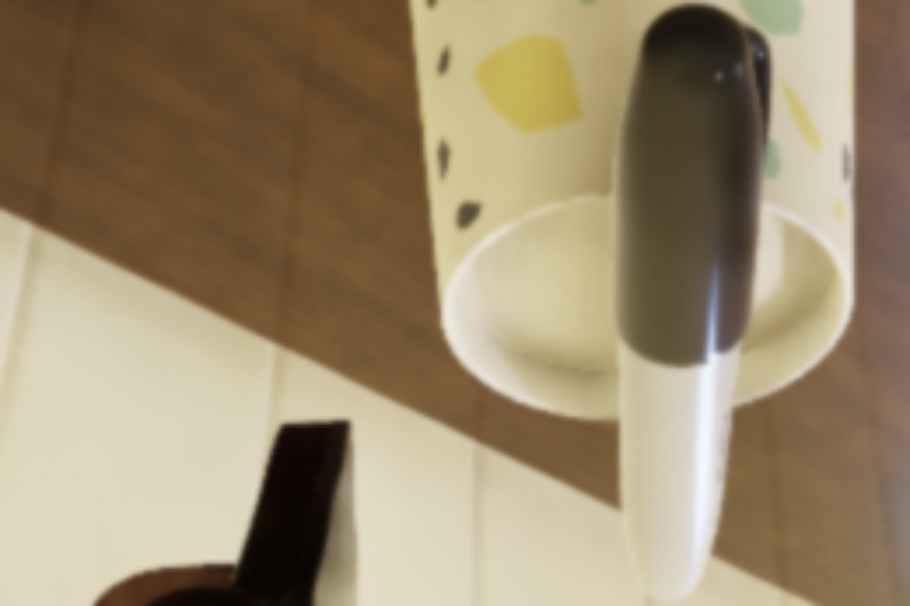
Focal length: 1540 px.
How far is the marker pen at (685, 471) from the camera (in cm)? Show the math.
Actual span ≈ 1.6 cm
Endpoints: (620, 471), (724, 471)
Span in the image = 724 - 620 = 104 px
Distance = focal length · actual span / span in the image = 1540 · 1.6 / 104 = 23.7 cm
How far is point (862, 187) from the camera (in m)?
0.368
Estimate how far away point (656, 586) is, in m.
0.270
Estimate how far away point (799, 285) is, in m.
0.230
